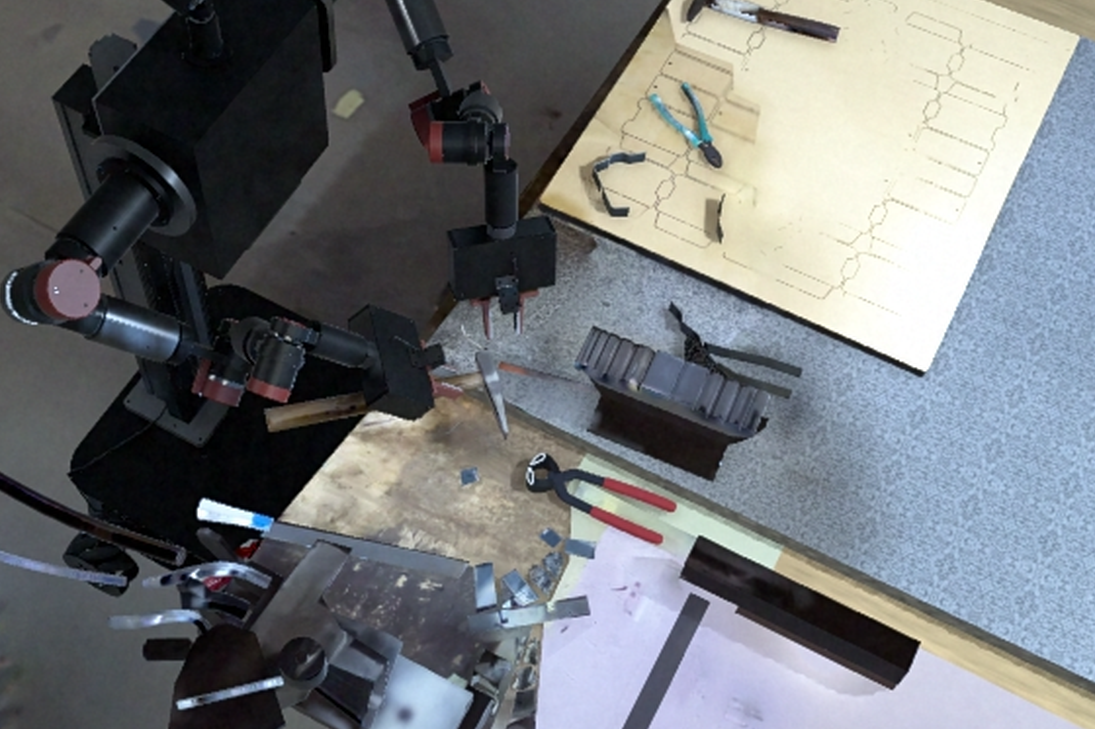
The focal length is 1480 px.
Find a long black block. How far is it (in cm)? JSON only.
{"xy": [892, 653], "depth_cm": 185.1}
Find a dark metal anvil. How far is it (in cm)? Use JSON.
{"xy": [644, 399], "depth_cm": 199.2}
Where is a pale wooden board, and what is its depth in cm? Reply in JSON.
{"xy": [808, 172], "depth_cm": 229.2}
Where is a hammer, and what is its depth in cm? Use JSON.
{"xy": [358, 405], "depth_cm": 203.3}
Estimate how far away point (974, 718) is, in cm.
189.4
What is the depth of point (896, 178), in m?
2.286
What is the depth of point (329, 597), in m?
1.978
